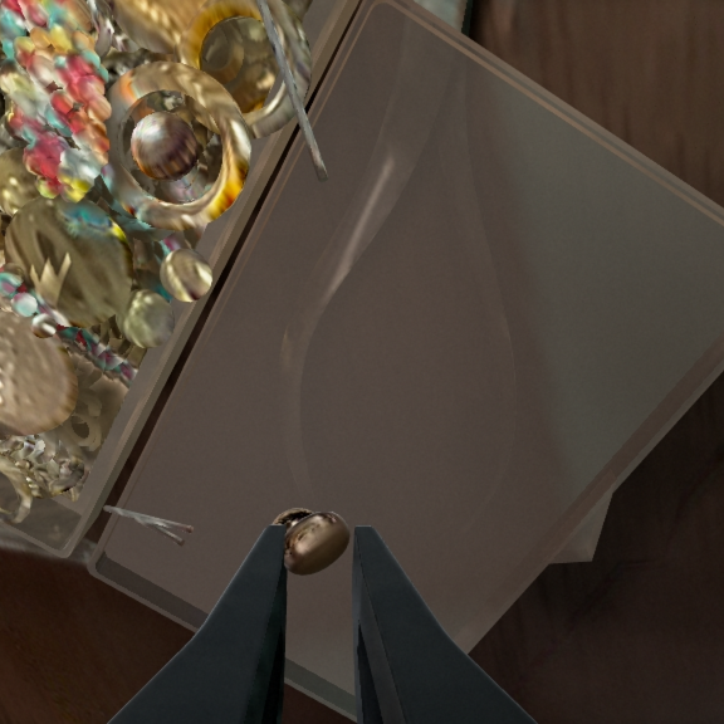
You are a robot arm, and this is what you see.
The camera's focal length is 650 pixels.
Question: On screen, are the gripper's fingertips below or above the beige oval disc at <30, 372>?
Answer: below

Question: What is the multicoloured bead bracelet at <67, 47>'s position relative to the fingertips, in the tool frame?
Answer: left by 1.6 inches, up by 2.9 inches, forward by 1.3 inches

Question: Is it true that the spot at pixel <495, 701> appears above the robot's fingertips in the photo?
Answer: no

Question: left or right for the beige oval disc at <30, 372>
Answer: left

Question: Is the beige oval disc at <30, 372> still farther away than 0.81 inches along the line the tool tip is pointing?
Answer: yes

